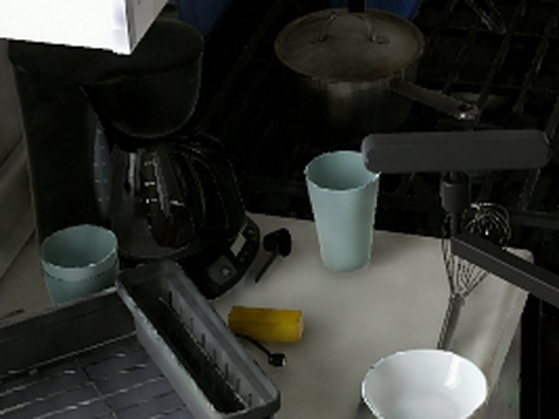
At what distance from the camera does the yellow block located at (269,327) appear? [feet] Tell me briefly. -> It's roughly 8.2 ft from the lens.
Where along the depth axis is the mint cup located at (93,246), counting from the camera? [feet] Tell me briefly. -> The depth is 8.1 ft.
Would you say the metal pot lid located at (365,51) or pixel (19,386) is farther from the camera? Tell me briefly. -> I'd go with the metal pot lid located at (365,51).
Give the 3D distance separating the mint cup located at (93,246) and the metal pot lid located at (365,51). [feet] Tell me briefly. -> It comes to 1.7 ft.
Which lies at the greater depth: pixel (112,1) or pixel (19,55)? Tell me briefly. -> The more distant is pixel (19,55).
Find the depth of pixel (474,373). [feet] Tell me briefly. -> Looks like 7.8 ft.
